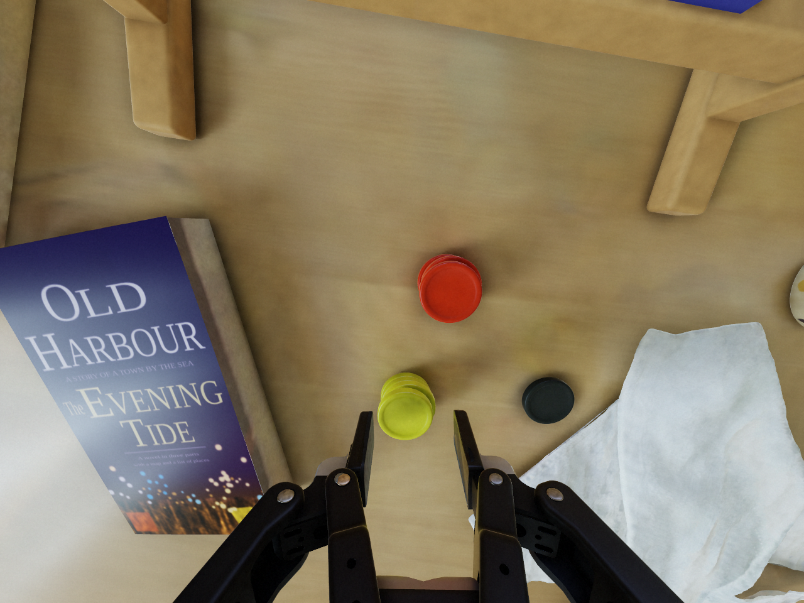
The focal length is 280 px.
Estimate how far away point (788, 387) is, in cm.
18.4
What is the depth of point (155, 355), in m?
0.144
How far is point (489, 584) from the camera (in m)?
0.070
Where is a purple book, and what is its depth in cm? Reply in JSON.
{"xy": [172, 428], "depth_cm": 15.6}
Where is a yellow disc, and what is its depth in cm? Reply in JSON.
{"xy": [411, 405], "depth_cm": 15.9}
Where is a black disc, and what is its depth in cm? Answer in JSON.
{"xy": [540, 398], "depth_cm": 17.8}
